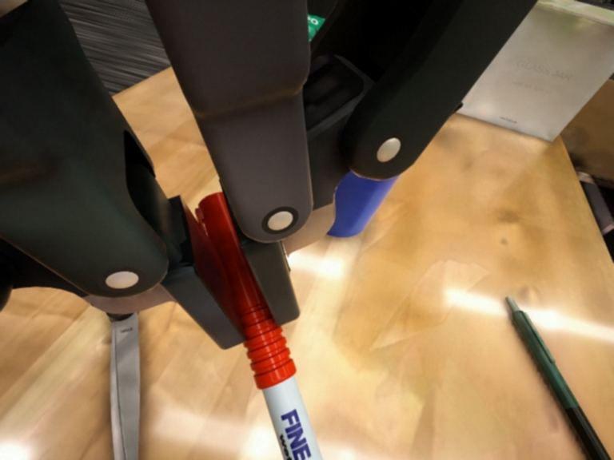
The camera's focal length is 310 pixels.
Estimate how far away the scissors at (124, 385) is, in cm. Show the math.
Actual size ≈ 1.6 cm
Opposite edges: (110, 386), (139, 385)
Apparent size = √((139 - 110)² + (386 - 385)²) = 29 px
Depth = focal length × actual size / apparent size = 310 × 1.6 / 29 = 17.1 cm
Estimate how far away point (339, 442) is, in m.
0.180
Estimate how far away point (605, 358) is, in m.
0.247
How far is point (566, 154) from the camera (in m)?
0.471
